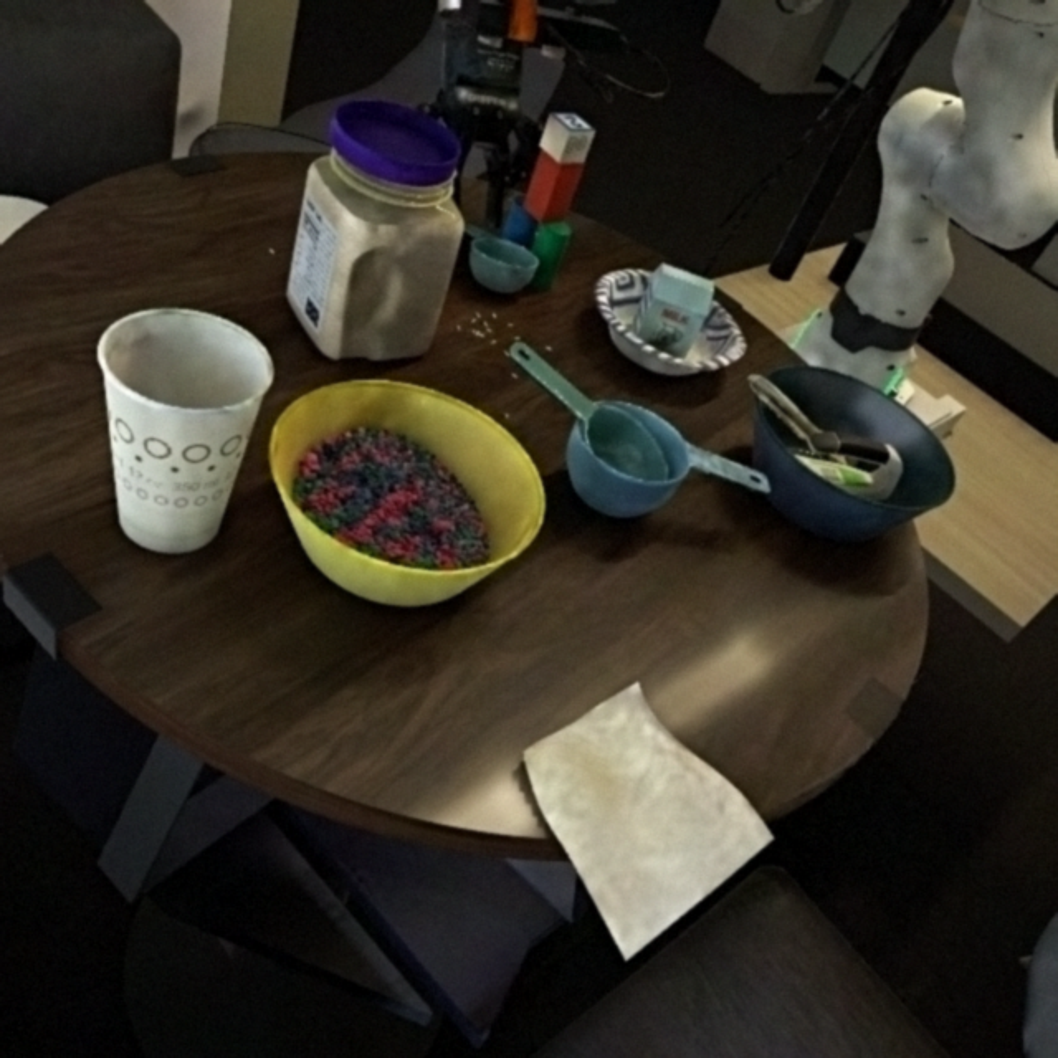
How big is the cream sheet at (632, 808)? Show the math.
Real size ≈ 12.0 cm
Edges: (570, 725), (700, 899)
Apparent size = sqrt((700 - 570)^2 + (899 - 725)^2) = 217 px
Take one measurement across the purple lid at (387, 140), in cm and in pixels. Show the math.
Real size ≈ 8.8 cm
Edges: (332, 122), (456, 163)
Apparent size = sqrt((456 - 332)^2 + (163 - 122)^2) = 131 px
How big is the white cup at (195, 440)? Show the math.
Real size ≈ 13.8 cm
Edges: (178, 309), (209, 542)
Apparent size = sqrt((209 - 178)^2 + (542 - 309)^2) = 235 px
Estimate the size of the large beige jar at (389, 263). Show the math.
Real size ≈ 12.4 cm
Edges: (294, 246), (451, 275)
Apparent size = sqrt((451 - 294)^2 + (275 - 246)^2) = 160 px
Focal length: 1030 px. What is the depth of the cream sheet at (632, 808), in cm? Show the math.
Depth = focal length * real size / apparent size = 1030 * 12.0 / 217 = 57.0 cm
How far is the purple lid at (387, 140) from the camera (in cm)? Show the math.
Depth = focal length * real size / apparent size = 1030 * 8.8 / 131 = 69.2 cm
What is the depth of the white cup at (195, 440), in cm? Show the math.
Depth = focal length * real size / apparent size = 1030 * 13.8 / 235 = 60.5 cm
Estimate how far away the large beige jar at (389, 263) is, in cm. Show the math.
Depth = focal length * real size / apparent size = 1030 * 12.4 / 160 = 79.8 cm
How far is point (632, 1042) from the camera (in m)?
1.171
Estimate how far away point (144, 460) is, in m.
0.556
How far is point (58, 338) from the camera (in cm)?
72.1
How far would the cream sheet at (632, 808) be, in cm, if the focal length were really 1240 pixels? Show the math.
Depth = focal length * real size / apparent size = 1240 * 12.0 / 217 = 68.6 cm
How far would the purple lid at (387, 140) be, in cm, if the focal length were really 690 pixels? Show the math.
Depth = focal length * real size / apparent size = 690 * 8.8 / 131 = 46.4 cm
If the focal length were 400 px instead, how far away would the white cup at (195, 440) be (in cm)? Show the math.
Depth = focal length * real size / apparent size = 400 * 13.8 / 235 = 23.5 cm
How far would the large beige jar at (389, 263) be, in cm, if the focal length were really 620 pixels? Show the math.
Depth = focal length * real size / apparent size = 620 * 12.4 / 160 = 48.0 cm
